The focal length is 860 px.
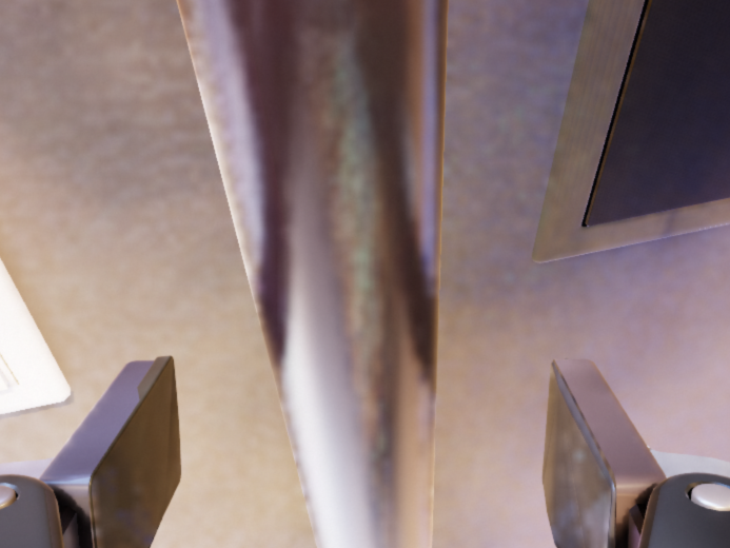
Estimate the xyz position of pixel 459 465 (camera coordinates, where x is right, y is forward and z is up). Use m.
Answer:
(0.061, 0.558, -0.123)

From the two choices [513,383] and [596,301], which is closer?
[596,301]

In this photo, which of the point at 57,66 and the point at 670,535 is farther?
the point at 57,66

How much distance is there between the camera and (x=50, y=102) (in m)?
0.272

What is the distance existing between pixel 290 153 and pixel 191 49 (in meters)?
0.011

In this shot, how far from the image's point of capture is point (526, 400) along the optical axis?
1.674ft

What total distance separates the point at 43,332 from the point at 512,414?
0.281 meters

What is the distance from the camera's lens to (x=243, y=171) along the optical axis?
77 mm

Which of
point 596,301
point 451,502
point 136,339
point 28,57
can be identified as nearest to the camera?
point 28,57

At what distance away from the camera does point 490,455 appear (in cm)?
55.8

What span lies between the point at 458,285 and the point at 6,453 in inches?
9.17

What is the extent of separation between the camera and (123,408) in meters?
0.108

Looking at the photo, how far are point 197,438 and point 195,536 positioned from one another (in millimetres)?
123

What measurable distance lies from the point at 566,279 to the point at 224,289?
0.167 metres

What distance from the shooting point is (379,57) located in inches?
2.55

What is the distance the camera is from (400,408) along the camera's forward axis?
108 millimetres

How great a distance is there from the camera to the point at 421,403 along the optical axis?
0.110 meters

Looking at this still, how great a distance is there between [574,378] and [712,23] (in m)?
0.240

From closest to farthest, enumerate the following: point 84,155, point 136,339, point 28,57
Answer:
point 28,57
point 84,155
point 136,339

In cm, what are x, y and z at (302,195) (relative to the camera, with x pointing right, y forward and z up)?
(-0.5, 7.6, 0.7)

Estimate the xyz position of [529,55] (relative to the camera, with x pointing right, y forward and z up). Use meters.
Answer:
(0.058, 0.304, 0.077)

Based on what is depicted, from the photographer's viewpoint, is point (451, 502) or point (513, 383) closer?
point (513, 383)

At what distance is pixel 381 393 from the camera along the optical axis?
10.3cm
